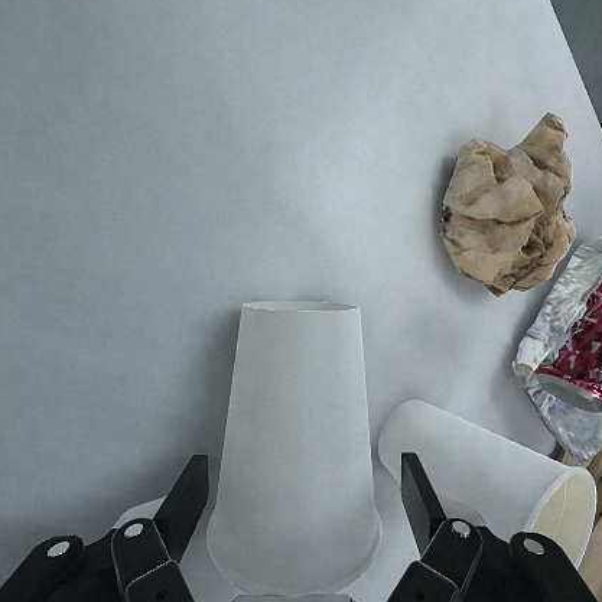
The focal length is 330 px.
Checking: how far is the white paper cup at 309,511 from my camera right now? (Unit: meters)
0.128 meters
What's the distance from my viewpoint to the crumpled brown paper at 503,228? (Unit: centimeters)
19.5 centimeters
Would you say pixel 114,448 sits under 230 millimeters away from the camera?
yes
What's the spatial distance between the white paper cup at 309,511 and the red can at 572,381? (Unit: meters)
0.264 meters
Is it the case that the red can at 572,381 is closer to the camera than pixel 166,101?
no
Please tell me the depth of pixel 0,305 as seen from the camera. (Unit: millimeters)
132 millimeters
